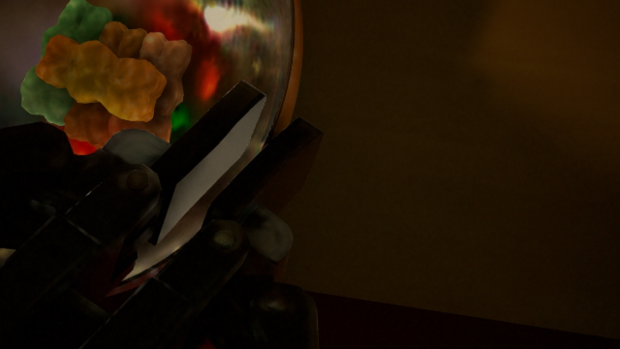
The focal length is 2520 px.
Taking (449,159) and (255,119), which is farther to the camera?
(449,159)

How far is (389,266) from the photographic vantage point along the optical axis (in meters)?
0.621

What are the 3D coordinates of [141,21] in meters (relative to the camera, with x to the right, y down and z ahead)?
(-0.042, -0.038, 0.624)

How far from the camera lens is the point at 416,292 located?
617 mm

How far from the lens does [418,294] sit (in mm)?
617

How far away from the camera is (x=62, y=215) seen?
1.698 feet

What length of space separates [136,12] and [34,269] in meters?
0.137

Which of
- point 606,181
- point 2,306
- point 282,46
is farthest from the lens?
point 606,181

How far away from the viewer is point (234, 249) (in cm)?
52.4

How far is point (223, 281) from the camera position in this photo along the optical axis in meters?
0.519

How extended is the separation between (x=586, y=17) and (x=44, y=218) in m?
0.188

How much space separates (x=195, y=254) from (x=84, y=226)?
2.4 centimetres

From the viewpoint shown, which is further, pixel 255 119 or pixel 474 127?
pixel 474 127

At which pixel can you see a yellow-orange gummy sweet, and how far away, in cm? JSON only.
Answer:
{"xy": [133, 94], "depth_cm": 60.2}

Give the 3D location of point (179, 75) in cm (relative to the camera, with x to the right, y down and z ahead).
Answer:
(-3.2, -2.4, 61.4)

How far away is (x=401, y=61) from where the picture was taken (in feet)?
2.144

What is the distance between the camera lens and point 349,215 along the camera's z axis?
2.060 feet
